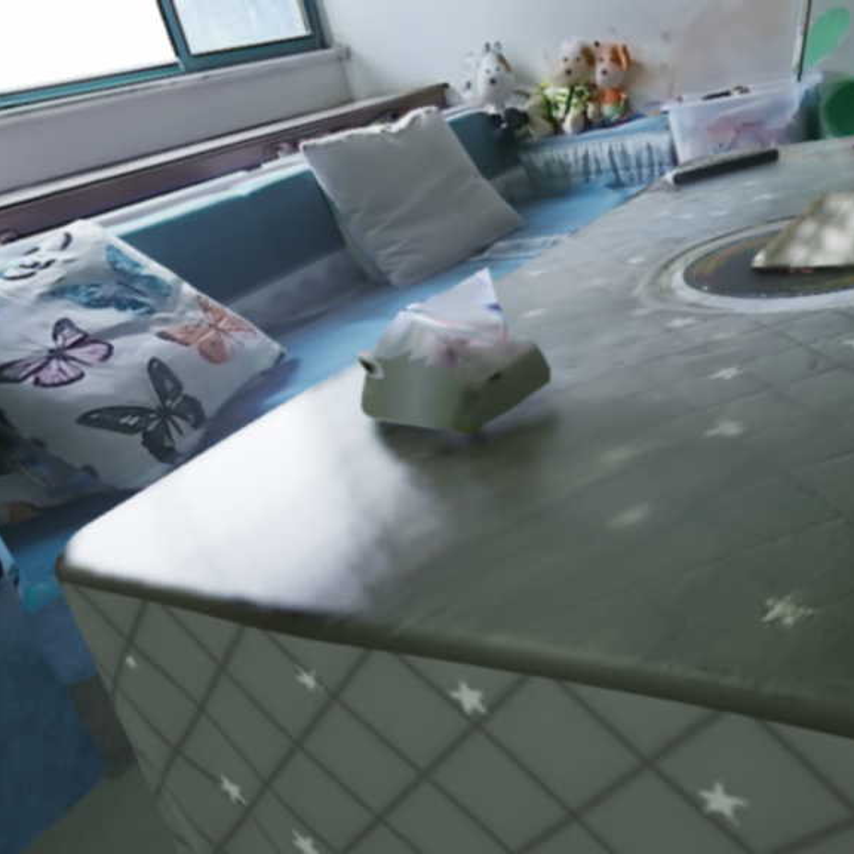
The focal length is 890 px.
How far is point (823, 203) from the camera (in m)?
0.957
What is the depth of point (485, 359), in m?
0.598
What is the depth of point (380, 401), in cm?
64.5
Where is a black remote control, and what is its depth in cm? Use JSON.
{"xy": [696, 171], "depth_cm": 122.7}
